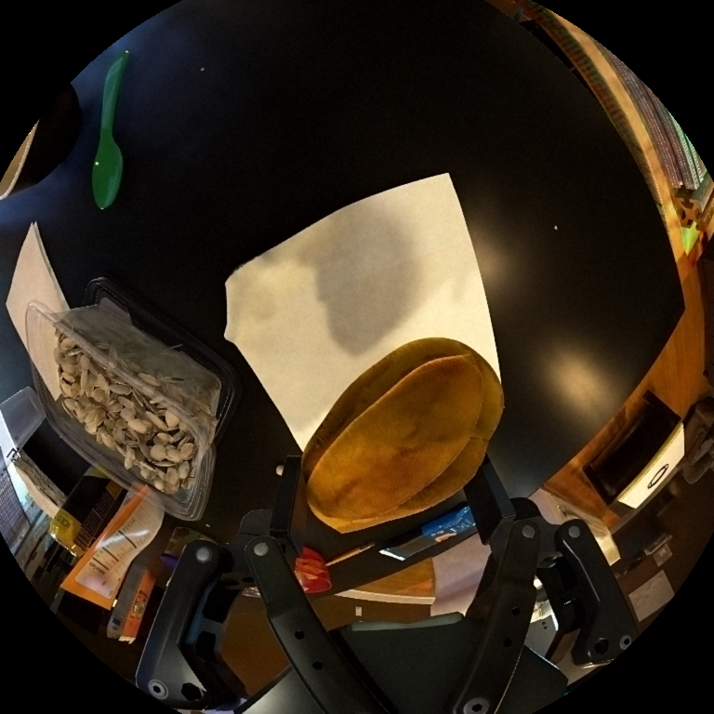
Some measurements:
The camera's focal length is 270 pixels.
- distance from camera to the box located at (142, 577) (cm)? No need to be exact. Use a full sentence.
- The box located at (142, 577) has a depth from the camera of 47 centimetres.
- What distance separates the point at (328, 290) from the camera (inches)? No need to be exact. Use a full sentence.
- In camera coordinates, the point at (328, 290) has a depth of 6 inches.
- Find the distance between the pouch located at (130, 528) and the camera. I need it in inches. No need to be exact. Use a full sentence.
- The depth of the pouch located at (130, 528) is 8 inches.
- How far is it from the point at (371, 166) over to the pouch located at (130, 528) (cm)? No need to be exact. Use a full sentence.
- The vector from the point at (371, 166) to the pouch located at (130, 528) has a length of 41 centimetres.
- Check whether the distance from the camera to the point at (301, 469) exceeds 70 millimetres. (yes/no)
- Yes.
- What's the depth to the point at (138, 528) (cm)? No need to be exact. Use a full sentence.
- The point at (138, 528) is at a depth of 21 centimetres.
